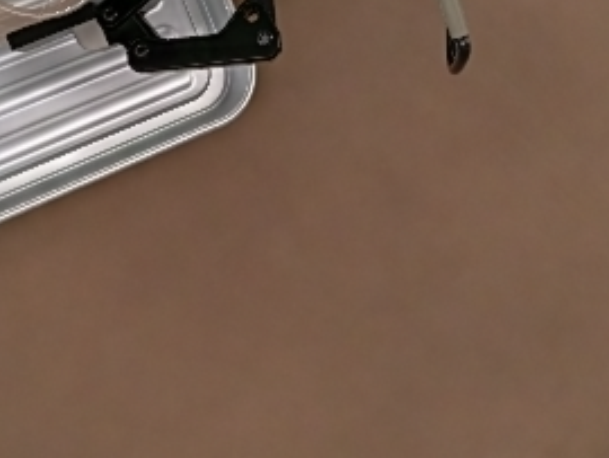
Question: From the camera, how far is the spot at pixel [113, 163]?
A) 40 centimetres
B) 83 centimetres
C) 10 centimetres
D) 20 centimetres
Answer: A)

Question: is the spot at pixel [197, 131] closer than 23 centimetres to the camera
A) No
B) Yes
Answer: A)

Question: How far back from the lens is the spot at pixel [249, 262]?
A) 72 centimetres
B) 45 centimetres
Answer: B)

Question: How far is the spot at pixel [127, 307] from me, looking through this camera?
A) 16 centimetres
B) 42 centimetres
C) 10 centimetres
D) 26 centimetres
Answer: B)

Question: Depth reading at the spot at pixel [429, 244]?
A) 50 centimetres
B) 11 centimetres
C) 23 centimetres
Answer: A)

Question: Find the depth of the spot at pixel [170, 222].
A) 43 centimetres
B) 24 centimetres
Answer: A)

